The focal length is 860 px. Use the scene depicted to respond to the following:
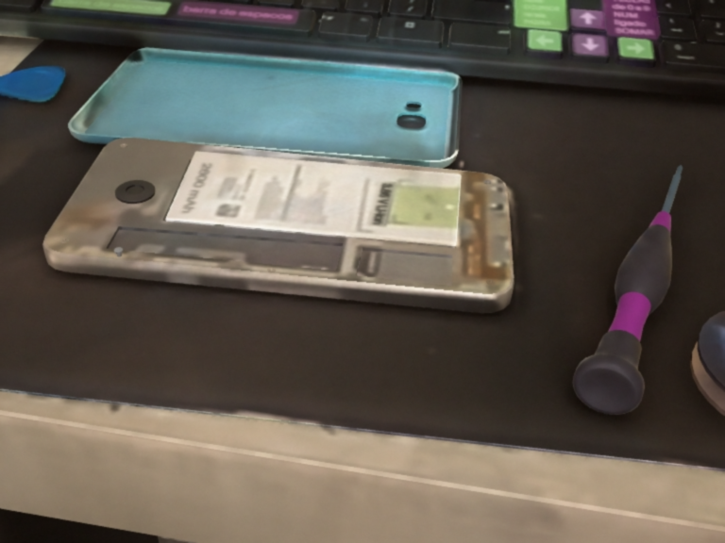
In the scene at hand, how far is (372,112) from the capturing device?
1.127ft

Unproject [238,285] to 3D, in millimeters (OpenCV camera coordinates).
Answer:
(-37, 4, 255)

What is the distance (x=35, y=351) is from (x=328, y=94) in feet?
0.556

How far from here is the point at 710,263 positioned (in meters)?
0.278

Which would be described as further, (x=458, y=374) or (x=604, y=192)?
(x=604, y=192)

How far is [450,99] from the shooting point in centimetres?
35.4

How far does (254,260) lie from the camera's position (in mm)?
259

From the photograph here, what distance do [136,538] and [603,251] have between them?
2.540 feet

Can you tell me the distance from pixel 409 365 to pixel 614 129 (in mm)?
161

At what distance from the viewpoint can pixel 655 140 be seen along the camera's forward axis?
338 mm

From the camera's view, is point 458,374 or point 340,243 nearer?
point 458,374

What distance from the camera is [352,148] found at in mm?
322

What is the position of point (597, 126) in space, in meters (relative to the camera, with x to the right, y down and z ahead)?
(0.094, -0.058, 0.345)

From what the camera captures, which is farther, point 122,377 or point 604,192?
point 604,192

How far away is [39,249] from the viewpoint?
271 millimetres

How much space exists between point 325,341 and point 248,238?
46 millimetres

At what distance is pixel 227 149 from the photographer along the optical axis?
305 mm
